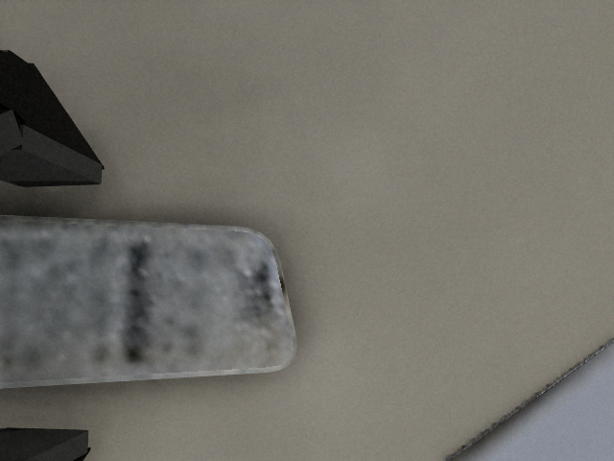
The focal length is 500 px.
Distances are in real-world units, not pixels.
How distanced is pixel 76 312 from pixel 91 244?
0.82 inches

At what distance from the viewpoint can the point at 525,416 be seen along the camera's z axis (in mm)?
208

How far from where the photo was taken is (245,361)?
161 mm

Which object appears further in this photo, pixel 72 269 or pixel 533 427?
pixel 533 427

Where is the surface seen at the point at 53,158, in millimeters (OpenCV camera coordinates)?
(-66, -19, 129)

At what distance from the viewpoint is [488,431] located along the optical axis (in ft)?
0.670

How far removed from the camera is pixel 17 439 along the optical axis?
135 mm

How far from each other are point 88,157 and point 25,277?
0.040 metres

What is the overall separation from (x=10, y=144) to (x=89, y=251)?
0.046 m

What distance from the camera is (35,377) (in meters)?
0.144

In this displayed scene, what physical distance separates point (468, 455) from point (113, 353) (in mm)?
142

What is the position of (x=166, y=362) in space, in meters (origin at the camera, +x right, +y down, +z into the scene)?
(-0.043, 0.041, 0.154)

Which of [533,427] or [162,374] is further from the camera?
[533,427]

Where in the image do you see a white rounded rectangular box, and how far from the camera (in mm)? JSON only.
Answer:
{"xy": [153, 309], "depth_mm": 155}

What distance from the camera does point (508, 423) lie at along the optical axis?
206 millimetres

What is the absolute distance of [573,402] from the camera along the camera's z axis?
0.707ft

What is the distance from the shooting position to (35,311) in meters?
0.146
